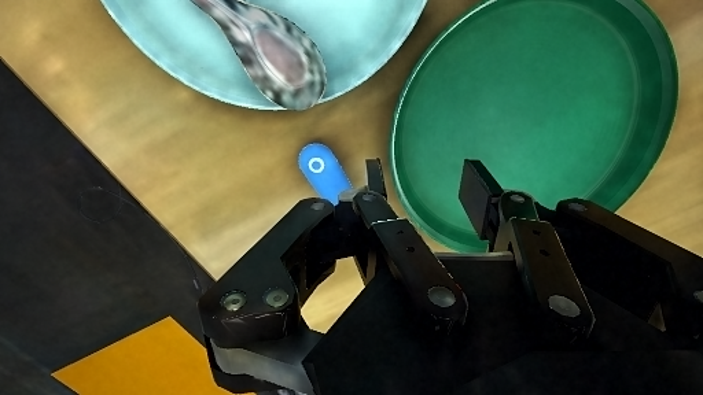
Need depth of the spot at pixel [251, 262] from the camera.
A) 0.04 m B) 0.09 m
B
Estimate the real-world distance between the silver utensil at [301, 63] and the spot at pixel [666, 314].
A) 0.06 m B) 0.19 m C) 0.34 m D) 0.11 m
B
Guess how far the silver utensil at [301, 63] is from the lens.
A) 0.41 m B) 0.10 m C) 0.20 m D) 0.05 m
C
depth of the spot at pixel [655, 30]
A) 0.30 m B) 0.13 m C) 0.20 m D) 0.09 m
C
